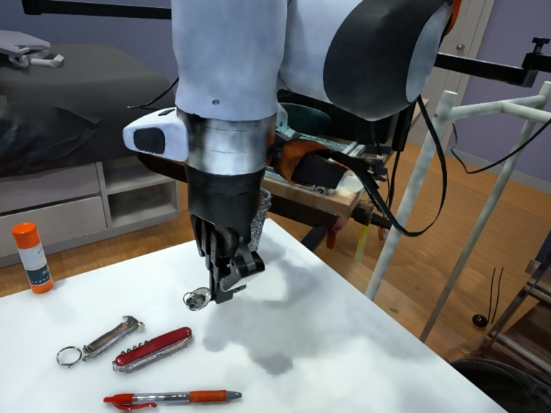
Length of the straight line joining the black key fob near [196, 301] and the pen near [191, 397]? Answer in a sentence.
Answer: As the crow flies, the black key fob near [196, 301] to the pen near [191, 397] is 3.9 in.
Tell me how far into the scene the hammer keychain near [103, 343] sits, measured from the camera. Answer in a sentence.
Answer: The estimated depth of the hammer keychain near [103, 343] from the camera is 16.8 in.
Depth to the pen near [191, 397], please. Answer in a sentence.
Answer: The camera sees the pen near [191, 397] at a depth of 14.9 in.
